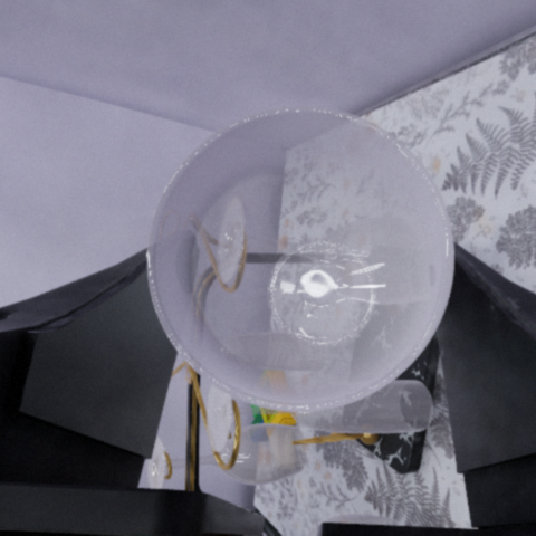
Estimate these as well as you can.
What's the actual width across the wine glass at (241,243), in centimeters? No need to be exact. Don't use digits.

Six centimetres

